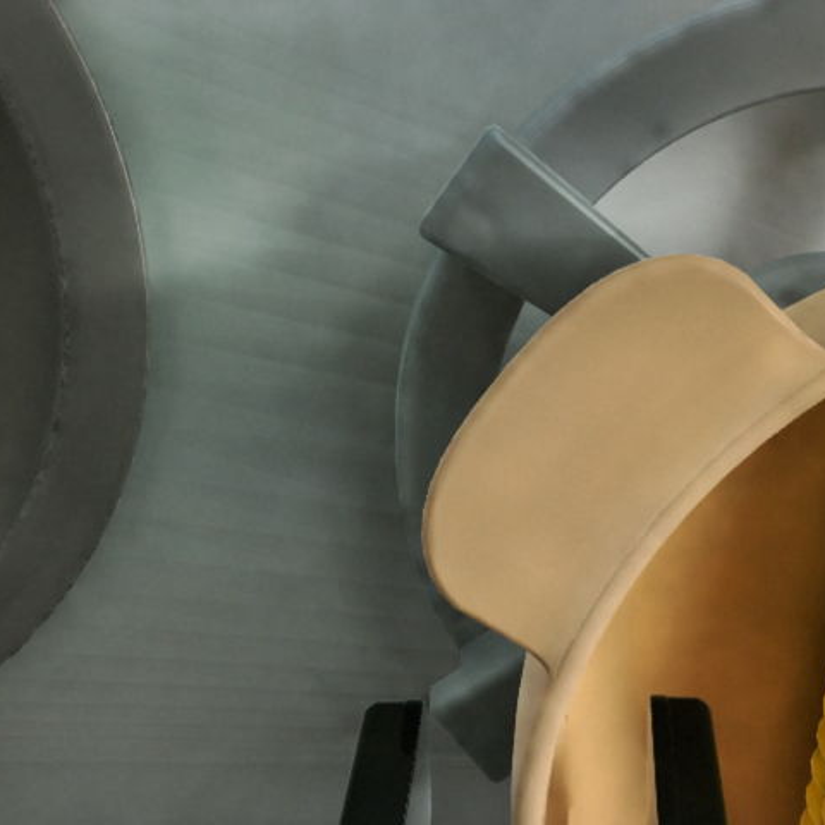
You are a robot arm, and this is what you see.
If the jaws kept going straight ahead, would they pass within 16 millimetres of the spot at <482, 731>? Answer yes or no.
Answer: No.
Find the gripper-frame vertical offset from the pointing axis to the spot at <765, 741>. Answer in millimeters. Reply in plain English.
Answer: For the arm to point straight at the spot at <765, 741>, its up/down shift in the tool frame is 20 millimetres down.
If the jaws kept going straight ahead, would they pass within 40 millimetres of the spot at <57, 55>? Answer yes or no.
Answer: No.
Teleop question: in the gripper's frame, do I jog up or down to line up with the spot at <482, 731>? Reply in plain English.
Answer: In the gripper frame, pointing straight at the spot at <482, 731> requires the gripper to move down.
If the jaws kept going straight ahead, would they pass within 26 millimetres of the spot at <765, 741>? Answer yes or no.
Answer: No.
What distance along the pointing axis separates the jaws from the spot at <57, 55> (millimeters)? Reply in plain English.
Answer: To be level with the spot at <57, 55>, the gripper must still advance 63 millimetres.
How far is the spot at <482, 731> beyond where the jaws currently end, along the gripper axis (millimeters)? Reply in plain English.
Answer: For the fingertips to be even with the spot at <482, 731>, the arm must advance 32 millimetres.
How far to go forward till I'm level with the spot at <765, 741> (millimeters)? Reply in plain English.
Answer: Only counting the approach direction, the spot at <765, 741> is forward of the fingertip plane by 25 millimetres.
